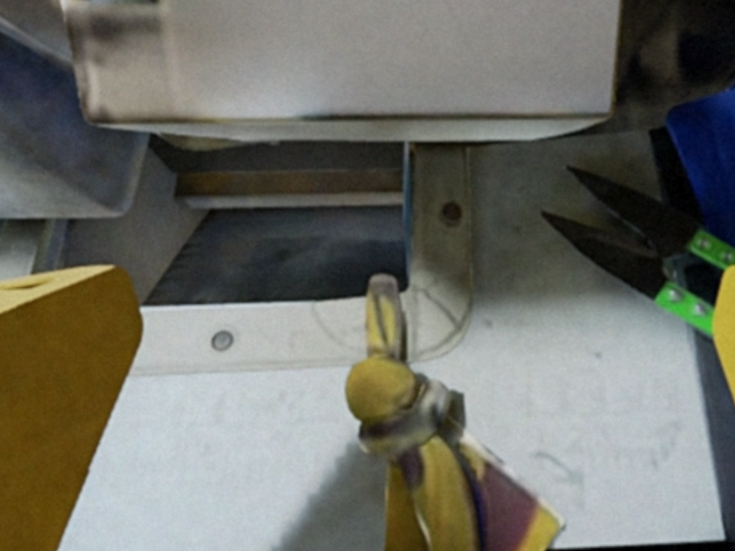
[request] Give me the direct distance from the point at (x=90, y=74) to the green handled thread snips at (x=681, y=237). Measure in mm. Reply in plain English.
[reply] Between the point at (x=90, y=74) and the green handled thread snips at (x=681, y=237), the distance is 143 mm.
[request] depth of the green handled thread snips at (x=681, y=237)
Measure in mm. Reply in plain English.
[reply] The distance from the camera to the green handled thread snips at (x=681, y=237) is 139 mm.
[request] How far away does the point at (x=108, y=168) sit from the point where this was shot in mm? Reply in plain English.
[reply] The distance between the camera and the point at (x=108, y=168) comes out to 147 mm.
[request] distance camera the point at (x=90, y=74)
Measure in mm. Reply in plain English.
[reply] The depth of the point at (x=90, y=74) is 76 mm.
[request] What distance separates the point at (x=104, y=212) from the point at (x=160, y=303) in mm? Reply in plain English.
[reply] A straight line from the point at (x=104, y=212) to the point at (x=160, y=303) would be 67 mm long.
